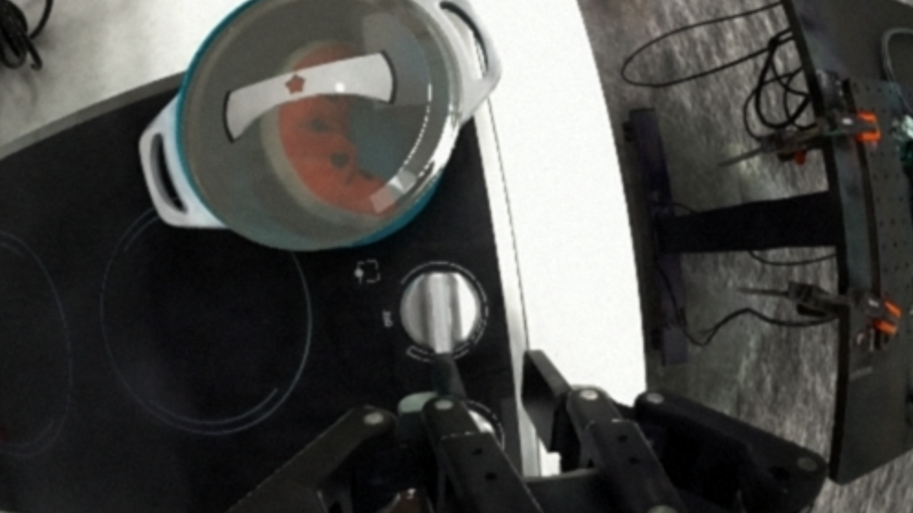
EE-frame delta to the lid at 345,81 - 0.049 m left, 0.103 m up and 0.009 m forward
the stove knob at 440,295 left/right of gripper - left
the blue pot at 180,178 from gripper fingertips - 0.141 m
